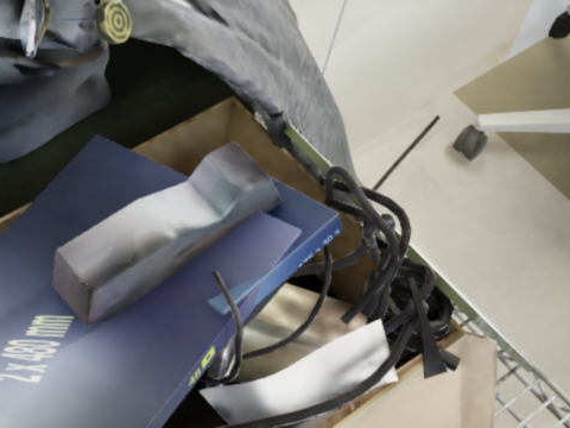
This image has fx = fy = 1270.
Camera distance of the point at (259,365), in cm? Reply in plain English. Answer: The point at (259,365) lies at roughly 88.7 cm from the camera.
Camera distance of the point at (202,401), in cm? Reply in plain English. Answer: The z-distance from the camera to the point at (202,401) is 89.7 cm.
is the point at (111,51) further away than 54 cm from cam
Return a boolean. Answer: True
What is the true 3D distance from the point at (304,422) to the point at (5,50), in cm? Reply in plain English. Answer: The 3D distance between the point at (304,422) and the point at (5,50) comes to 31.4 cm.
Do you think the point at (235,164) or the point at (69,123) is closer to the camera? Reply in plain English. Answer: Of the point at (235,164) and the point at (69,123), nearest the camera position is the point at (235,164).
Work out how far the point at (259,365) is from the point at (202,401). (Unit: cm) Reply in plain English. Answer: The distance separating the point at (259,365) and the point at (202,401) is roughly 5.0 cm.
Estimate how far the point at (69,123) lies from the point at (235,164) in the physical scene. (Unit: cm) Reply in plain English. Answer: The point at (235,164) and the point at (69,123) sit about 18.1 cm from each other.
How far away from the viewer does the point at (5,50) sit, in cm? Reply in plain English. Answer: From where the picture was taken, the point at (5,50) is about 82.3 cm away.
